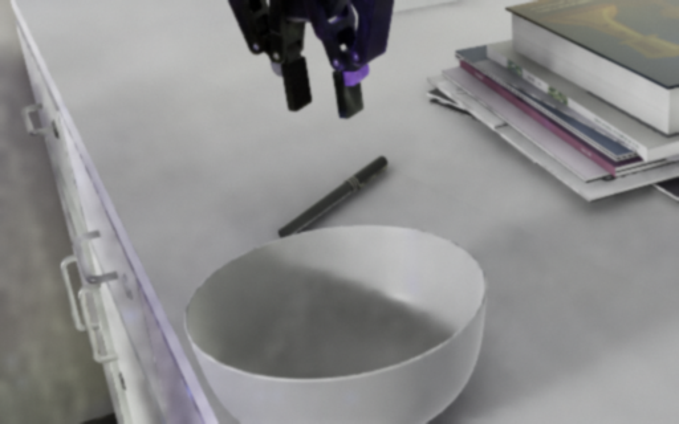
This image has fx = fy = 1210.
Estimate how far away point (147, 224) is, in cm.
95.2
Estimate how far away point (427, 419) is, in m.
0.646
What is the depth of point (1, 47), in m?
1.781
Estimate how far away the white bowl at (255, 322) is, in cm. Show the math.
True size: about 17.1 cm
Opposite edges: (184, 324), (484, 324)
Apparent size = 484 - 184 = 300 px
Depth = focal length * true size / apparent size = 1210 * 17.1 / 300 = 69.0 cm
